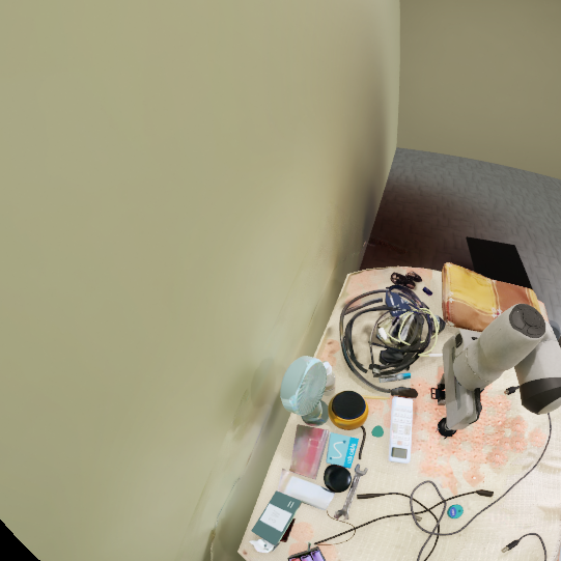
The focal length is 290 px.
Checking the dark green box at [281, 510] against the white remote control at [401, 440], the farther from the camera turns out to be the white remote control.
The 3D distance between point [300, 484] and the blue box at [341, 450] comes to 10.9 cm.
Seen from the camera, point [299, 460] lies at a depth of 49.7 cm.
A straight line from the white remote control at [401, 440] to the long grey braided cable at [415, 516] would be 17.0 cm long.
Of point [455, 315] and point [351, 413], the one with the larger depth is point [455, 315].
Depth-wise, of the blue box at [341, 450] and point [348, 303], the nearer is the blue box at [341, 450].
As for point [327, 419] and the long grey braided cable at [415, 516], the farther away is point [327, 419].
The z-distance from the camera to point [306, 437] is 53.0 cm.
